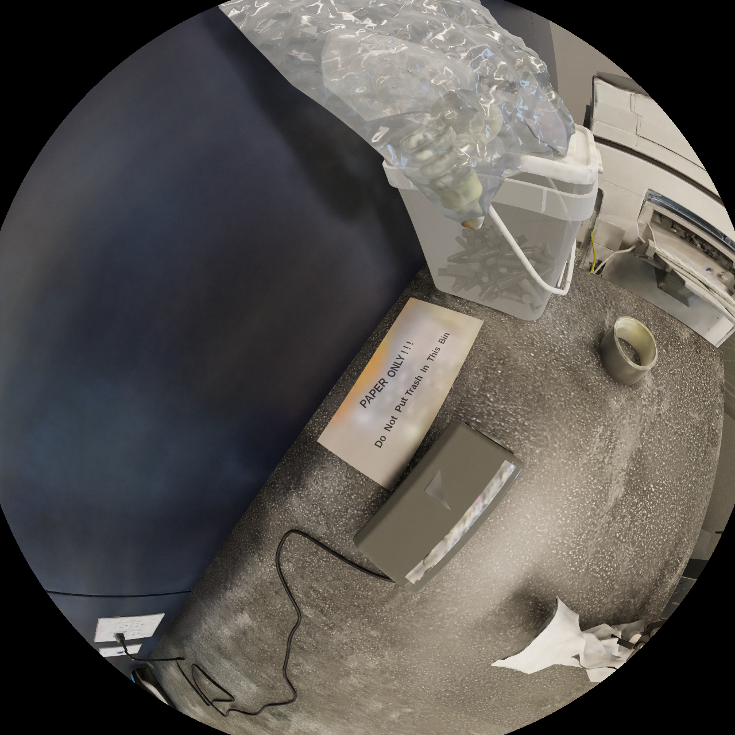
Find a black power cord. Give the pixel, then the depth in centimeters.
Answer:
(339, 557), 28.0 centimeters

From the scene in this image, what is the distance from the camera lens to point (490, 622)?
19.1 centimetres

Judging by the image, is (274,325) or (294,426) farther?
(294,426)

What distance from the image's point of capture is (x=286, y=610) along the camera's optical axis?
264 mm

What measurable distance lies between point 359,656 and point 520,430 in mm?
369

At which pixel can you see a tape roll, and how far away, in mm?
(621, 370), 239 mm

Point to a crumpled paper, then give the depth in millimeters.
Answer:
(559, 606), 134 millimeters

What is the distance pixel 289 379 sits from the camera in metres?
0.324

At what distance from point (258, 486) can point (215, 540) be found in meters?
0.128

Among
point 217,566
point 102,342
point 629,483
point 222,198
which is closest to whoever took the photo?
point 102,342

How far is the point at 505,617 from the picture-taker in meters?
0.188

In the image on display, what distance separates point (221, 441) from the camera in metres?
0.274

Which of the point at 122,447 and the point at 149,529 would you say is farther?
the point at 149,529

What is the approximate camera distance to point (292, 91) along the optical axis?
5.79 inches

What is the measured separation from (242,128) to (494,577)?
508 mm

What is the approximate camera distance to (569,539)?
207mm

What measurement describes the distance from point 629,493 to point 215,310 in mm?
506

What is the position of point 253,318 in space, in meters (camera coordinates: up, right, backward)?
(0.048, -0.113, -0.249)

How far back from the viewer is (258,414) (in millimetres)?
306

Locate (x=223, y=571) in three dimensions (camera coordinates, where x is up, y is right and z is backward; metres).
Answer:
(-0.340, -0.241, -0.315)
